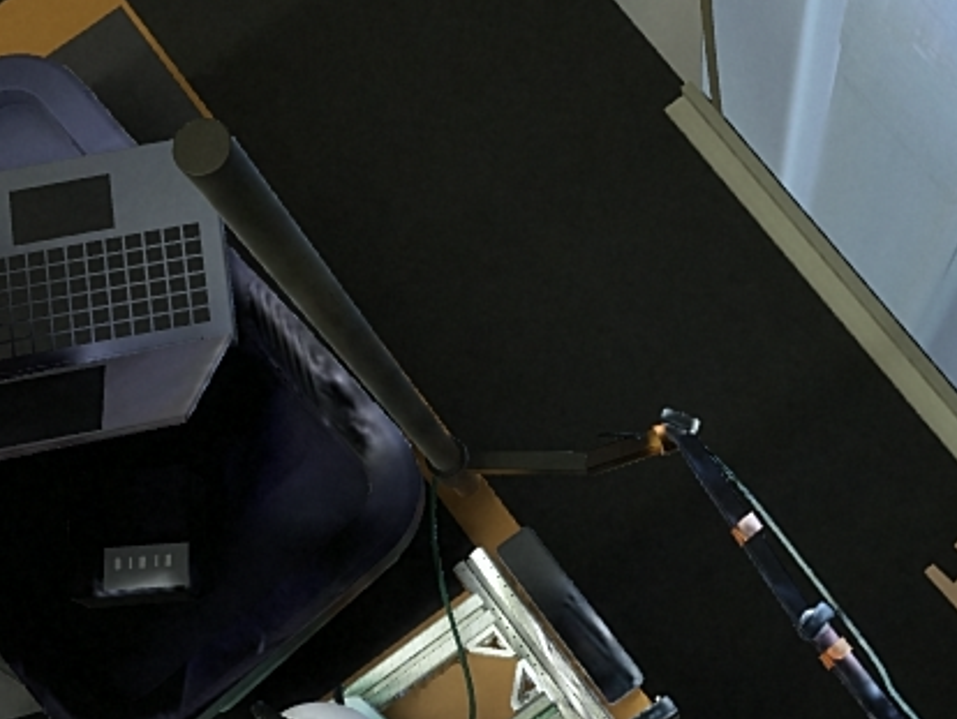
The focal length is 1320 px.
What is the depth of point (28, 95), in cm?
133.3
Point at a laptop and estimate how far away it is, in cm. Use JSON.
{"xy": [38, 350], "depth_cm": 126.0}
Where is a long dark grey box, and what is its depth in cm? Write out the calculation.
Location: (535, 572)
Edges: (510, 536), (628, 693)
Span in pixels = √((628 - 510)² + (693 - 536)²) = 196 px
True span ≈ 20.1 cm
Depth = focal length × true span / span in pixels = 1320 × 20.1 / 196 = 135.4 cm
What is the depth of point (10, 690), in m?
1.40
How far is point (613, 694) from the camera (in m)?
1.32
